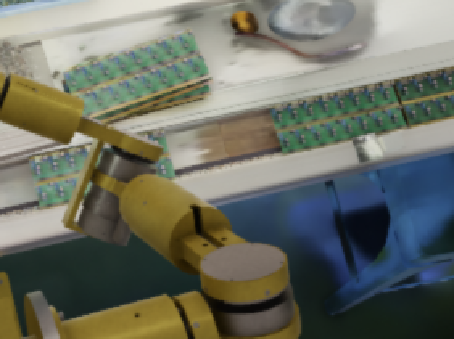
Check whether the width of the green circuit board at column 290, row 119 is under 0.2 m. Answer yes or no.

Yes

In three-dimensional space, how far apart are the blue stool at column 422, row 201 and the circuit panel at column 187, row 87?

0.68 m

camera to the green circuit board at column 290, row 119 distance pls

1.85 m

